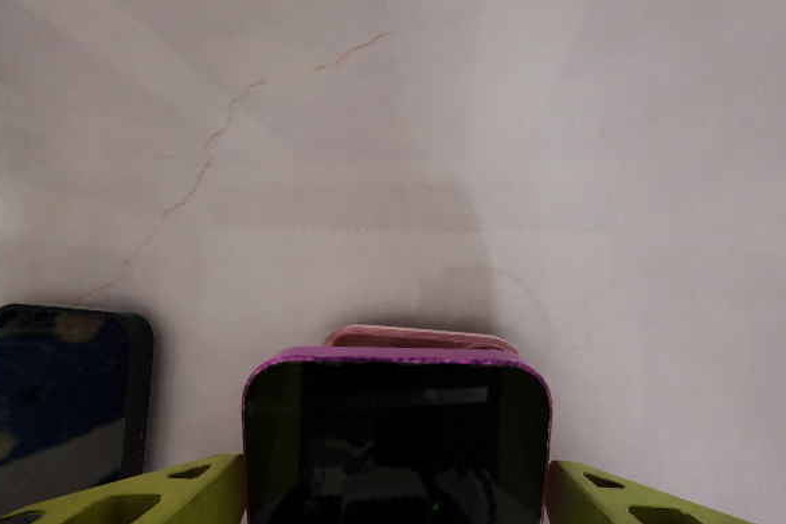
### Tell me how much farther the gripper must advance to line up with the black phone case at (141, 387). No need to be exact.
Roughly 6 centimeters.

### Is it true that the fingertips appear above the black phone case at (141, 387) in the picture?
No.

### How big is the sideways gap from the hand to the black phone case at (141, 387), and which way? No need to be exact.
Looks like 11 centimeters to the left.

